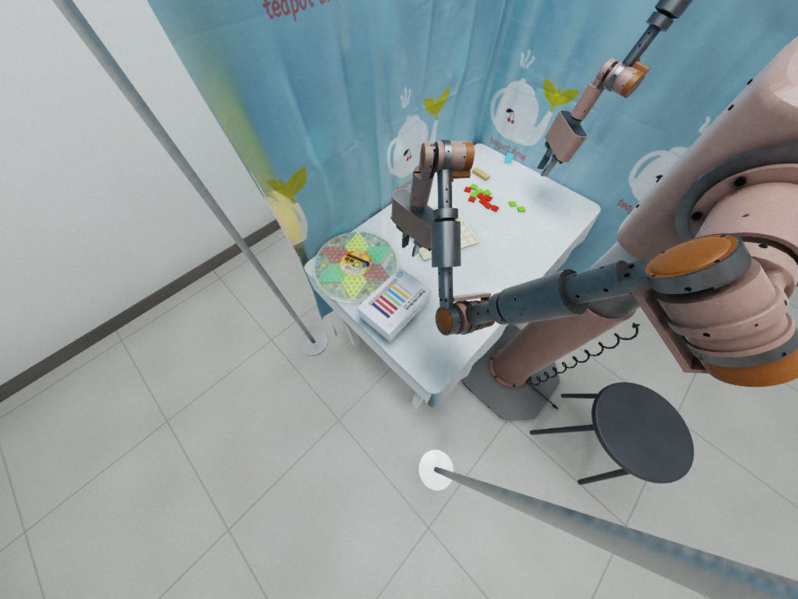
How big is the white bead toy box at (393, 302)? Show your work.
True span ~ 19.5 cm
Edges: (371, 326), (416, 279)
Apparent span = sqrt((416 - 371)**2 + (326 - 279)**2) = 65 px
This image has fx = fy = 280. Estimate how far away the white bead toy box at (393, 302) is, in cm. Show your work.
Depth = focal length * true span / apparent span = 280 * 19.5 / 65 = 84.0 cm
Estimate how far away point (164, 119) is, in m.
1.20
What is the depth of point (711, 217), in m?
0.35
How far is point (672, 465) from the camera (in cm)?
90.6
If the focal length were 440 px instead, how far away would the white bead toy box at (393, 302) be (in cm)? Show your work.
Depth = focal length * true span / apparent span = 440 * 19.5 / 65 = 132.0 cm
